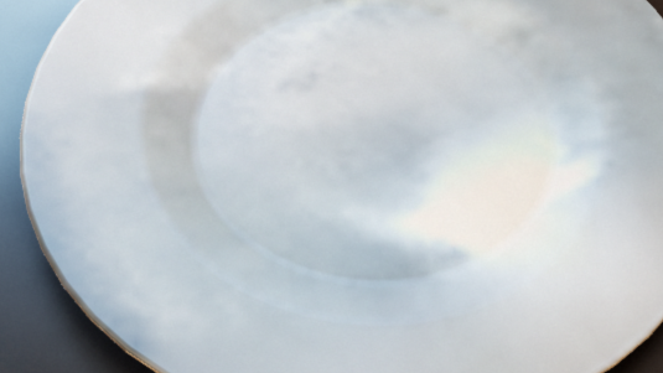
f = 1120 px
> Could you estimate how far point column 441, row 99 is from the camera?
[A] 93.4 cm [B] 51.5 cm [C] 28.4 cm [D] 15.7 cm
C
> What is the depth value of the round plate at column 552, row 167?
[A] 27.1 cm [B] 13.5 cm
A
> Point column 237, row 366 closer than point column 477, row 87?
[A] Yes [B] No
A
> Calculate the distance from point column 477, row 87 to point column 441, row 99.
1.0 cm.
